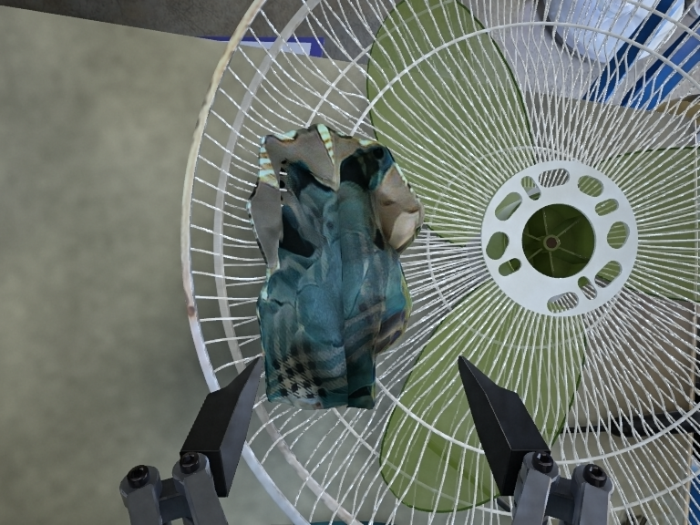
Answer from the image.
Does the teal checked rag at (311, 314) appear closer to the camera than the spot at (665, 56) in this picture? yes
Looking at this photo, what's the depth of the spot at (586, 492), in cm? 10.0 centimeters, roughly.
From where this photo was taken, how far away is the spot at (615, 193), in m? It's 0.243 meters away.
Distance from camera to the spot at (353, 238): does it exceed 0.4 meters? no
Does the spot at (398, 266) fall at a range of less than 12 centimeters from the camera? no
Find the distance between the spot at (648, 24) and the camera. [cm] Approximately 45.2 centimeters.
